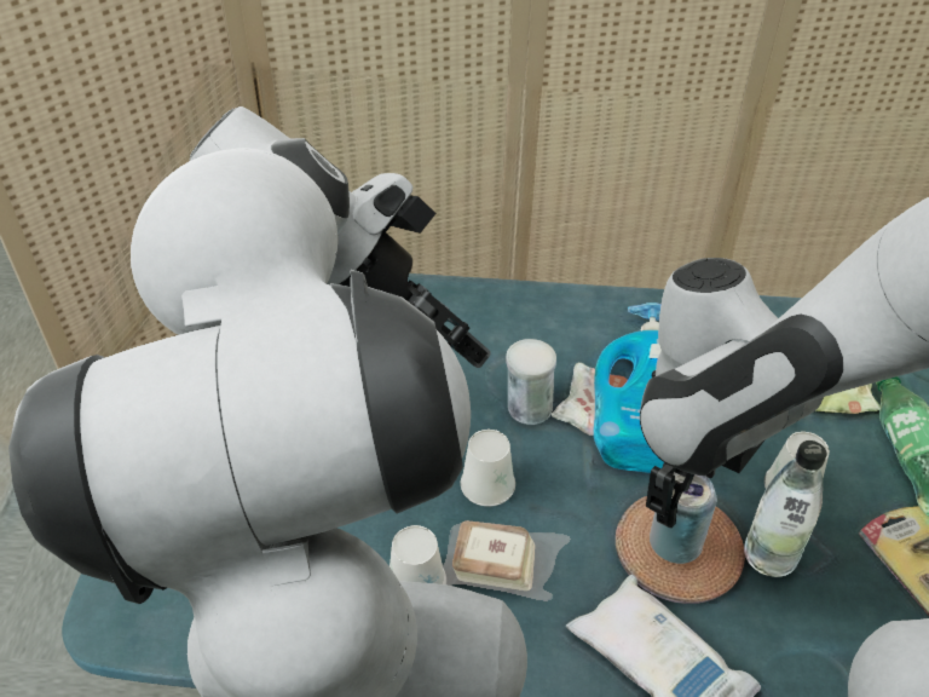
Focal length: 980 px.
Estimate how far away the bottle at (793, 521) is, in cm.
108.1
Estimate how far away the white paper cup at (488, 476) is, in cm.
127.7
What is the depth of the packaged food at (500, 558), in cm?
118.9
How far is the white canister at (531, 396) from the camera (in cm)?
138.1
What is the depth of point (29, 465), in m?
0.432
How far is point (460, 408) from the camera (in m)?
0.461
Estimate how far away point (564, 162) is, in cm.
200.6
